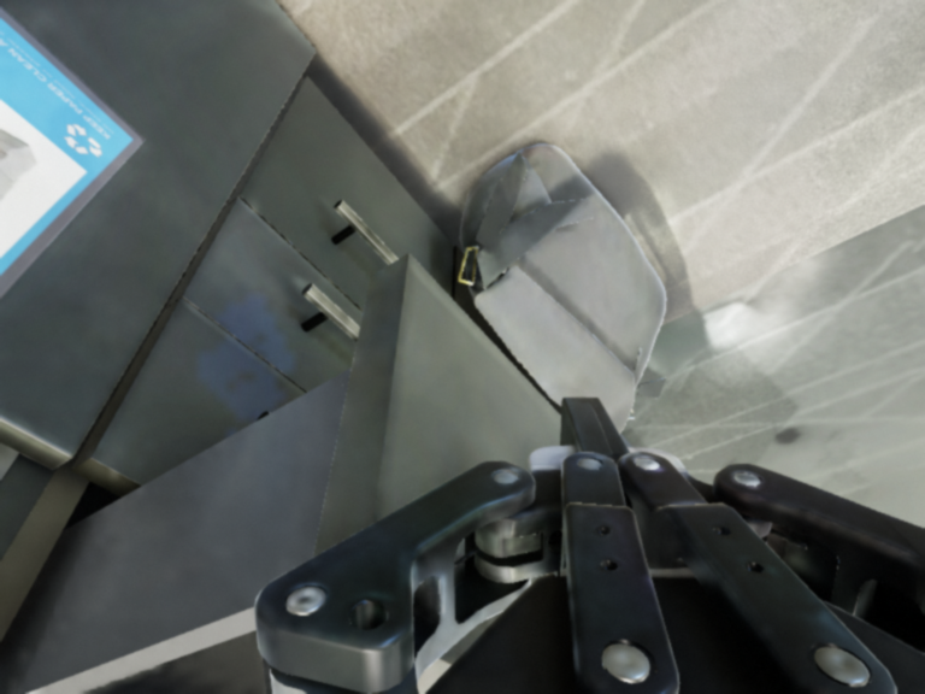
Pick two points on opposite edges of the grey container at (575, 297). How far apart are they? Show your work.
Physical size: about 44.4 cm
Opposite edges: (482, 175), (651, 397)
Size in the image = sqrt((651 - 482)^2 + (397 - 175)^2) = 279 px
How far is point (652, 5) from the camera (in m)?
0.779
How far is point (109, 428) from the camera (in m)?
0.341
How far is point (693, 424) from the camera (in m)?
1.347
